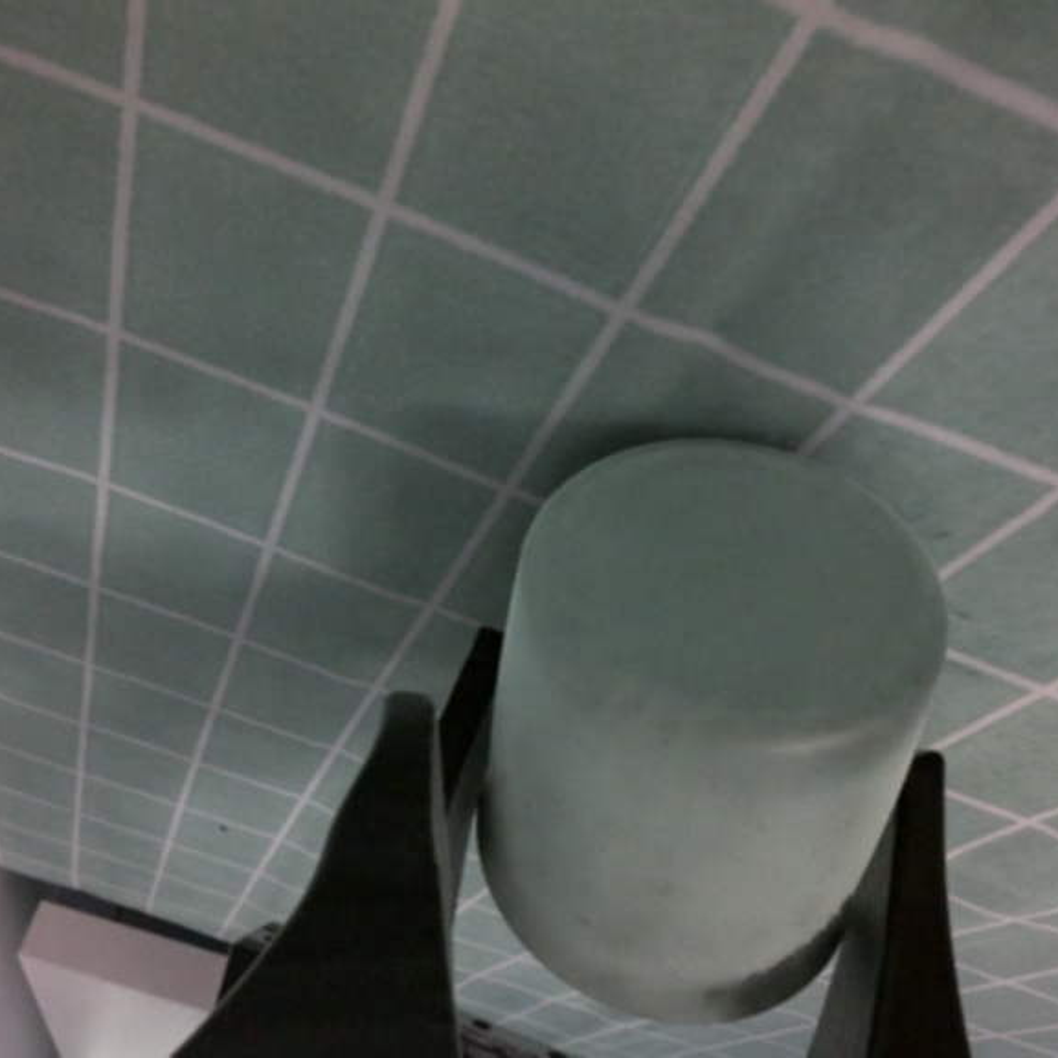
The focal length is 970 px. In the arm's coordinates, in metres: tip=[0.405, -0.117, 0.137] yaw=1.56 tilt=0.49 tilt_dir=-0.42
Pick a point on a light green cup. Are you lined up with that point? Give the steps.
Light green cup: pixel (717, 862)
Where the gripper would land: (792, 405)
Gap right in the image ≈ -0.005 m
Gap up in the image ≈ -0.029 m
Image right, in the arm's axes = (cos(yaw), sin(yaw)) = (cos(1.56), sin(1.56)) = (0.011, 1.000)
Image up, in the arm's axes = (-sin(yaw), cos(yaw)) = (-1.000, 0.011)
Move = gap right · image right + gap up · image up = -0.005 · (0.011, 1.000) + (-0.029) · (-1.000, 0.011) = (0.029, -0.005) m
Target = tip + move = (0.405, -0.117) + (0.029, -0.005) = (0.434, -0.122) m
Length of the move = √(0.029² + (-0.005)²) = 0.029 m
Lined up (within 0.02 m)? 0.029 ≥ 0.02, so no
